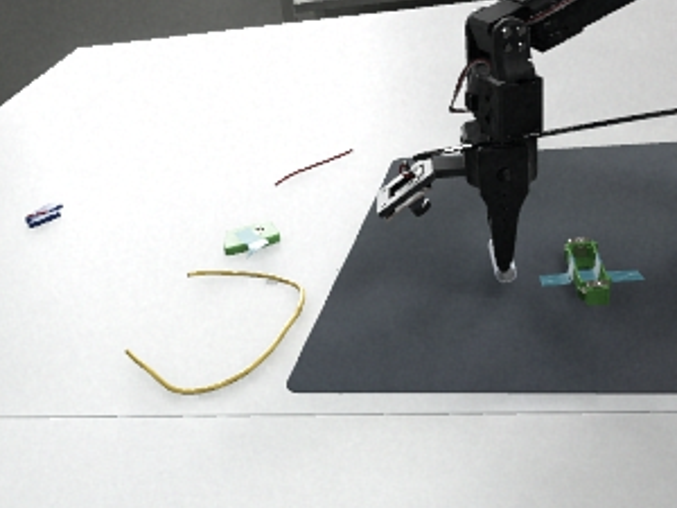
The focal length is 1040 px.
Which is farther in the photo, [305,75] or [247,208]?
[305,75]

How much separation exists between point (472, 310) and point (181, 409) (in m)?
0.215

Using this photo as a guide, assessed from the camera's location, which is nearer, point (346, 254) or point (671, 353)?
point (671, 353)

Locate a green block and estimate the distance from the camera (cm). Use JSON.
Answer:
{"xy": [249, 233], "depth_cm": 89.4}

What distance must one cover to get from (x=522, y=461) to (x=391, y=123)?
0.619m

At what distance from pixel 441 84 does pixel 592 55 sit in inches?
7.25

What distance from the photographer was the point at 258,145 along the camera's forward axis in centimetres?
113.4

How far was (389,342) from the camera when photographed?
0.711 m

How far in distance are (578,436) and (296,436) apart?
0.162 meters

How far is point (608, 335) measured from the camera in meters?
0.684

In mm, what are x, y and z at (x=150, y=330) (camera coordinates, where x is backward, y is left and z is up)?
(-774, 141, -58)

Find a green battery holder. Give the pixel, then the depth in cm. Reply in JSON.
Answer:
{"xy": [583, 254], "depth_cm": 77.9}

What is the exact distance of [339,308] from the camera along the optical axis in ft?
2.508

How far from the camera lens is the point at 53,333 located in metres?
0.791

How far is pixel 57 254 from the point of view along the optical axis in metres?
0.933

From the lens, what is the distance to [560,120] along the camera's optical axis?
1.072 m

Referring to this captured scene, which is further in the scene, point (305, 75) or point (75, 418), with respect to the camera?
point (305, 75)

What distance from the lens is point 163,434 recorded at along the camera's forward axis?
0.645m

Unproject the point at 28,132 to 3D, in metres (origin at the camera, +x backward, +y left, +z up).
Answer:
(-1.314, 0.398, 0.157)
